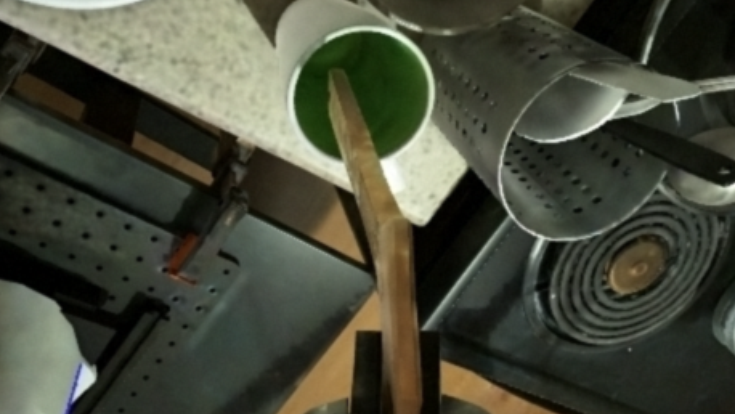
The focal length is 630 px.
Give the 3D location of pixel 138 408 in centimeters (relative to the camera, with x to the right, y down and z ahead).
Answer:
(-24.9, 22.1, 70.1)

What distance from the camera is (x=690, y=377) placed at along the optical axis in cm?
72.4

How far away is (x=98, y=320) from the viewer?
575 millimetres

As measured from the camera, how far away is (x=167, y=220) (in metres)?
0.602

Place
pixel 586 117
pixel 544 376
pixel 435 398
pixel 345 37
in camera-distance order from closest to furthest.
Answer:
1. pixel 435 398
2. pixel 586 117
3. pixel 345 37
4. pixel 544 376

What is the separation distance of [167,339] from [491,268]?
1.107 ft

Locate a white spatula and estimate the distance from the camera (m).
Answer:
[633, 82], 0.322 m

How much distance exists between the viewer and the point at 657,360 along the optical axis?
69.3cm

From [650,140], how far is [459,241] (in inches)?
8.96

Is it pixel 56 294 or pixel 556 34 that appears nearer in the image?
pixel 556 34

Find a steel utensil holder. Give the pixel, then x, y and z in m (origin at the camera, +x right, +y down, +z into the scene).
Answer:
(520, 74), at (0.090, -0.078, 0.365)

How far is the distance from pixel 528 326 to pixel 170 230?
36.0 cm

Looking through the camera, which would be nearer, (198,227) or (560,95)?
(560,95)

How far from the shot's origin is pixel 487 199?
1.835 ft

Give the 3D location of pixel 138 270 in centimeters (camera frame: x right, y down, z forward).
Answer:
(-21.5, 6.0, 60.6)

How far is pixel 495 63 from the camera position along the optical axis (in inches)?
15.46

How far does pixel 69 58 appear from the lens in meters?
1.164

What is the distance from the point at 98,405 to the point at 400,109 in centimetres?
45.6

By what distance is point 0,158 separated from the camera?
0.528 meters
